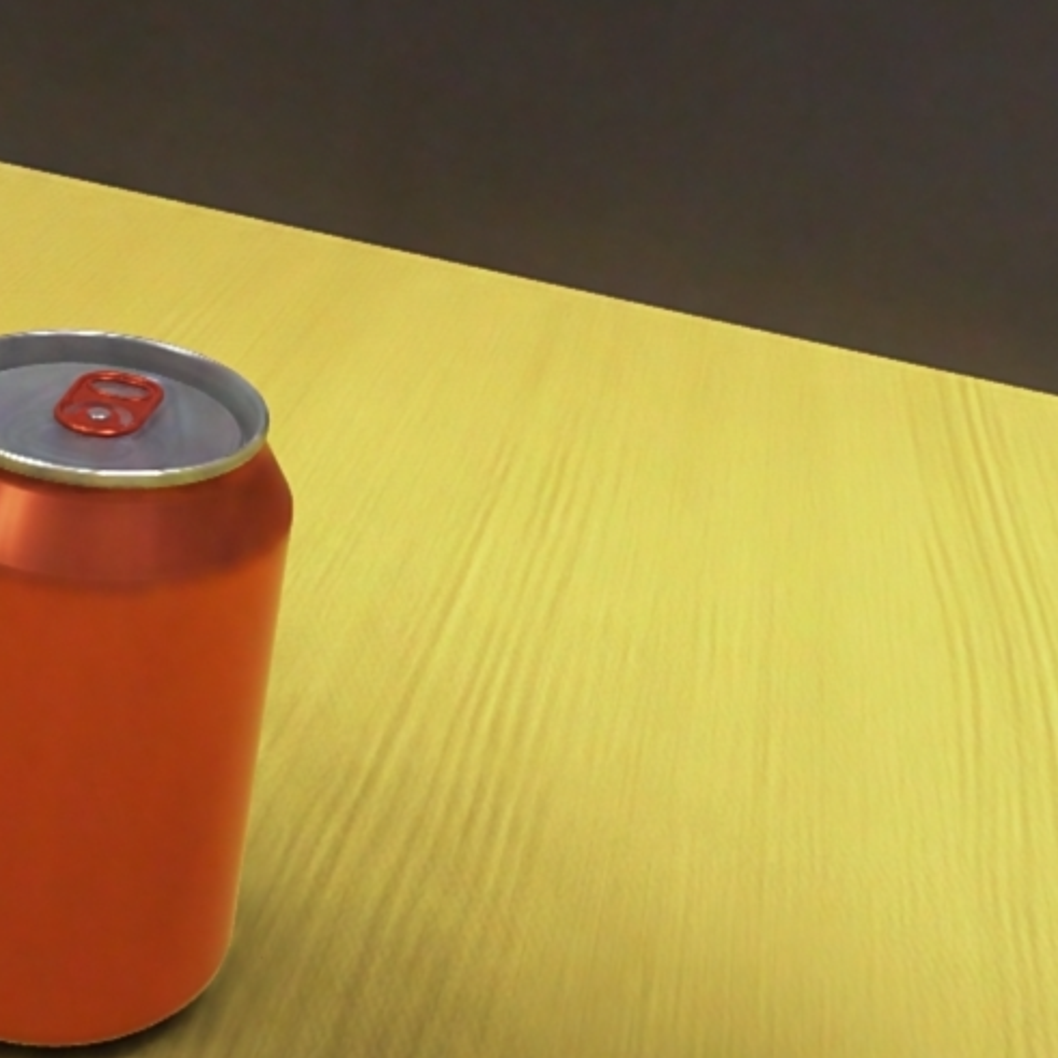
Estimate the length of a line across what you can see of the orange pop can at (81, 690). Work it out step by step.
Actual size ≈ 12.2 cm
Edge pixels: (73, 1044), (91, 330)
Apparent size = √((91 − 73)² + (1044 − 330)²) = 714 px
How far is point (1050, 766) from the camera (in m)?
0.453
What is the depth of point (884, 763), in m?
0.442
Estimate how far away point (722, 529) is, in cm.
54.5
